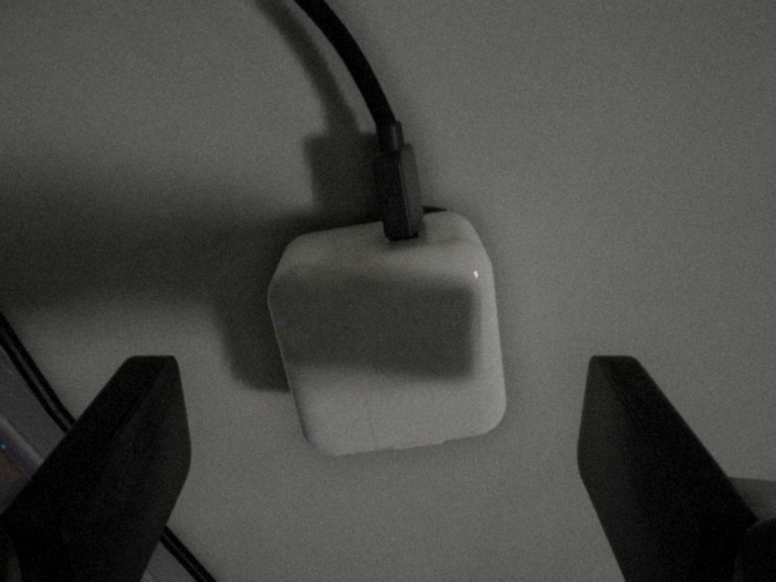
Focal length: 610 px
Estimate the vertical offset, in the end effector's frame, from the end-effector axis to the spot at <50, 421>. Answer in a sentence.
The TCP, moving up or down in the tool frame to center on the spot at <50, 421>, needs to go 0.037 m down.
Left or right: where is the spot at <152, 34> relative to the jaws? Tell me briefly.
Easy: left.
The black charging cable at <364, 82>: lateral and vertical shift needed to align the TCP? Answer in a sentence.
Move the gripper 0.003 m to the left and 0.047 m up.
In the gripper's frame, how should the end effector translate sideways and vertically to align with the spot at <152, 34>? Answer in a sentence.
The in-plane displacement from the gripper axis to the spot at <152, 34> amounts to 0.047 m to the left and 0.055 m up.
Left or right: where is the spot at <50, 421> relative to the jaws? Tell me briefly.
Left, that's it.
